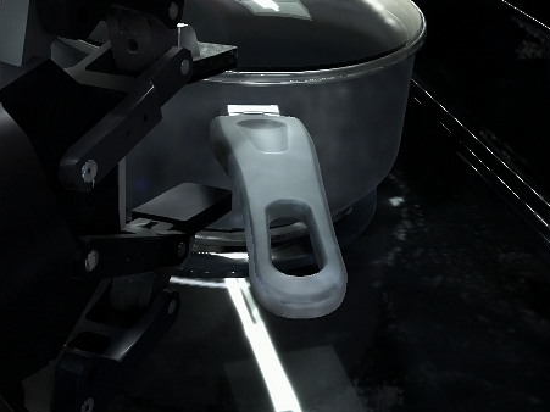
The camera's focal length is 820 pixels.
the depth at point [311, 333]?
1. 7 in
2. 14 in
2
I want to know how far point [416, 377] is from point [133, 393].
1. 4 in
2. 9 in
1
How big is the depth gap between point [133, 393] and point [137, 123]?
1. 2 in
2. 6 in
3. 1 in
4. 3 in
4
Straight-line distance, point [137, 123] to point [6, 411]?
1. 2 in
2. 3 in
2
What's the depth of point [6, 411] in this frame?
1. 4 in
2. 2 in
3. 1 in
4. 8 in
4
What is the distance between the camera and point [73, 53]?
1. 14 in
2. 8 in
3. 3 in
4. 5 in
1
